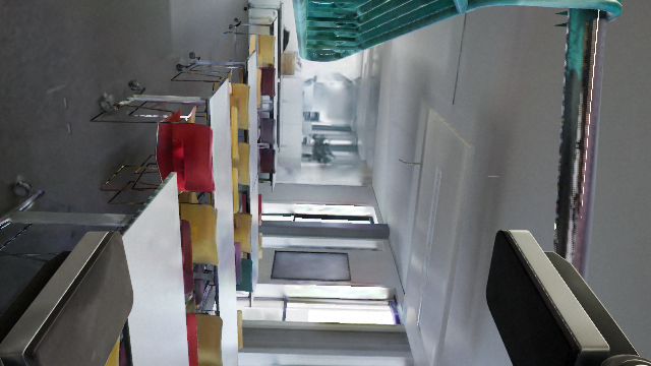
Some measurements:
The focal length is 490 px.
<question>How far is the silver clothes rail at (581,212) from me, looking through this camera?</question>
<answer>35.1 centimeters</answer>
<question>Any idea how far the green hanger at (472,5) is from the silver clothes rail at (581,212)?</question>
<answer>16.6 centimeters</answer>
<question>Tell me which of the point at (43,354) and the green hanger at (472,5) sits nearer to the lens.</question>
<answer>the point at (43,354)</answer>
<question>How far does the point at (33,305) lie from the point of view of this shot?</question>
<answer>8.7 centimeters</answer>
